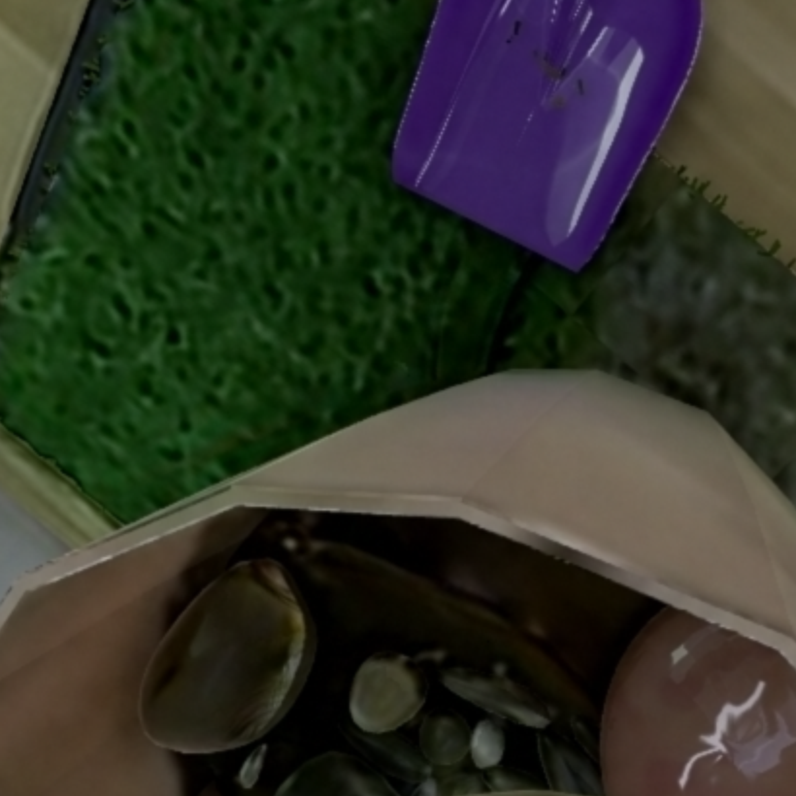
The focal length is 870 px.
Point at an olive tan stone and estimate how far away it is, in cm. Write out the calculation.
Location: (395, 690)
Edge pixels: (361, 725), (411, 659)
Apparent span = √((411 - 361)² + (725 - 659)²) = 83 px
Actual span ≈ 2.0 cm
Depth = focal length × actual span / apparent span = 870 × 2.0 / 83 = 21.0 cm
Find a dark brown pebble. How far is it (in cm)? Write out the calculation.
Location: (266, 630)
Edge pixels: (161, 745), (298, 590)
Apparent span = √((298 - 161)² + (745 - 590)²) = 207 px
Actual span ≈ 4.9 cm
Depth = focal length × actual span / apparent span = 870 × 4.9 / 207 = 20.6 cm
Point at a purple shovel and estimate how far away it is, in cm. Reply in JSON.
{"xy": [480, 88], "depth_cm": 25.5}
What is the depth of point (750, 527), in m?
0.14
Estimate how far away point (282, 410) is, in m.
0.31
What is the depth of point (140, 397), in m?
0.33
